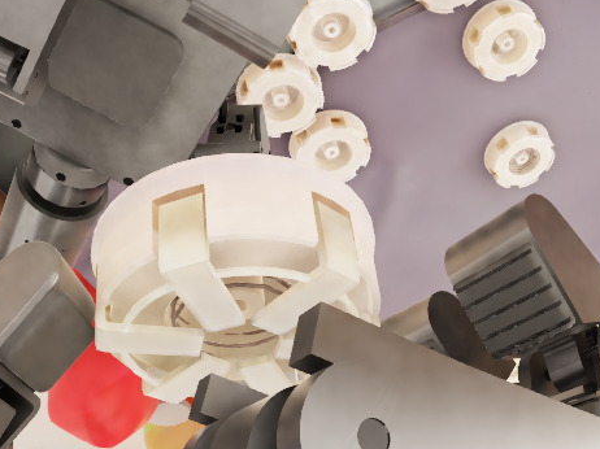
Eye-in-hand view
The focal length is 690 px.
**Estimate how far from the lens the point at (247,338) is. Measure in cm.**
about 16.0cm

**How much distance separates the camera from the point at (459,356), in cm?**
about 14.0cm

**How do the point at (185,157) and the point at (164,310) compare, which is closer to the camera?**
the point at (164,310)

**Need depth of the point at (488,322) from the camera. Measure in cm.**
about 13.1cm

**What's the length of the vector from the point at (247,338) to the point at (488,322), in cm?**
about 5.8cm

